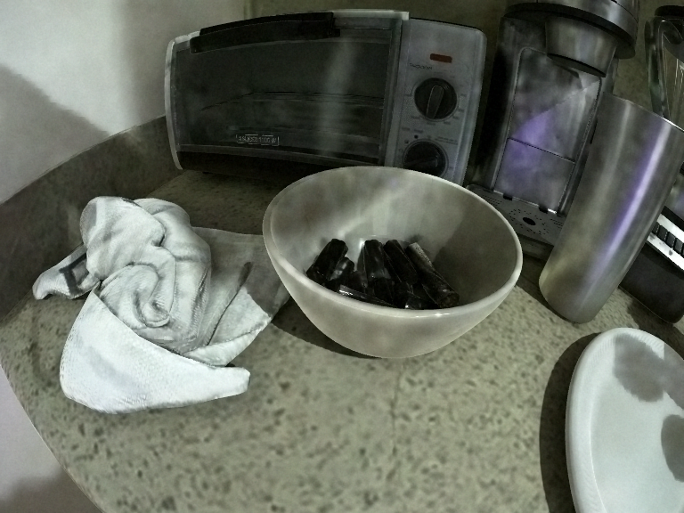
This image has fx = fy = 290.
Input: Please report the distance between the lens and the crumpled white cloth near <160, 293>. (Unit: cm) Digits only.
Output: 15.5
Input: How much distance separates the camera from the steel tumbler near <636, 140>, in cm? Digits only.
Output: 11.1
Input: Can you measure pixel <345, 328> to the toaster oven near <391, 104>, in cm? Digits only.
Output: 20.5
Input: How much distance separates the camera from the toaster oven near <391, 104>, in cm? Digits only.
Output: 23.9
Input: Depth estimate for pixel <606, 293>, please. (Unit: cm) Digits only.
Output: 17.4
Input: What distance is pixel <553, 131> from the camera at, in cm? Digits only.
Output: 27.0
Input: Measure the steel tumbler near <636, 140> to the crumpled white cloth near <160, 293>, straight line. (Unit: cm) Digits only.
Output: 32.0
